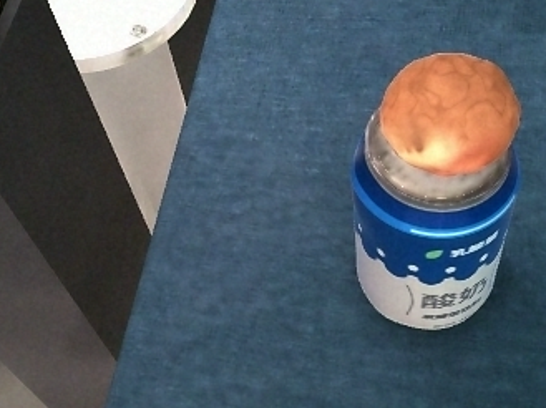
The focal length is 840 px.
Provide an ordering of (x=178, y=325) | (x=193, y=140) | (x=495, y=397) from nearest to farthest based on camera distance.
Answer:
(x=495, y=397), (x=178, y=325), (x=193, y=140)

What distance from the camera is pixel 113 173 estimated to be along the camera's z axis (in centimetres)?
74.7

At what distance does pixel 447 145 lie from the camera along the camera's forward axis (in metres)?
0.288

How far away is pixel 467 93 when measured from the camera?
28.6 cm

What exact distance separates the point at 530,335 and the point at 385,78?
16.9 centimetres

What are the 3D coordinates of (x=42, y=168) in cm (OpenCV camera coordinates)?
(-16.7, -2.6, 60.4)

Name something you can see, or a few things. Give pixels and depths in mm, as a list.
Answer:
- orange brown ball (443,90): 287 mm

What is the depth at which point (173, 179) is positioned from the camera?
461mm

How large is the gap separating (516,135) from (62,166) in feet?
1.129

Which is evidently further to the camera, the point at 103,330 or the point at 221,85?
the point at 103,330

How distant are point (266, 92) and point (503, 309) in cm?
18.2

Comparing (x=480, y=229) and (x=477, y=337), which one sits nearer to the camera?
(x=480, y=229)

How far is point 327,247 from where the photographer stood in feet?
1.409

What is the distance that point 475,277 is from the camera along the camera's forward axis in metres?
0.355

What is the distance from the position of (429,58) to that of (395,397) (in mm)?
164

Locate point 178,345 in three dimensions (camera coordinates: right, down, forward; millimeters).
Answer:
(-46, 69, 409)

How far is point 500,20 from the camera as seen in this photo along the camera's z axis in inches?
19.60

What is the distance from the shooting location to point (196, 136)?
0.475 meters
